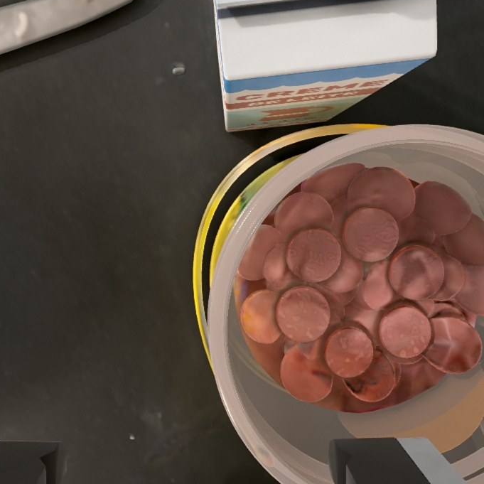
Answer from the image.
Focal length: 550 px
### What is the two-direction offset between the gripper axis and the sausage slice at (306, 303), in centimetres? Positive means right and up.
+6.5, -2.7

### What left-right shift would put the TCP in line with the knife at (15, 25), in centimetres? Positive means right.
-13.7

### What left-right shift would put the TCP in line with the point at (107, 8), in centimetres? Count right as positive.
-7.0

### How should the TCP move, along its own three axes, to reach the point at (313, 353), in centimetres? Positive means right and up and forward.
+6.9, -5.9, +25.0

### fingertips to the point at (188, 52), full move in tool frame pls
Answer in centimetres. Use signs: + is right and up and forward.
-1.1, +14.6, +32.8

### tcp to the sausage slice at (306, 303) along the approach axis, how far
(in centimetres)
25.3

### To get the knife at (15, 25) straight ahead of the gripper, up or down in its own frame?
up

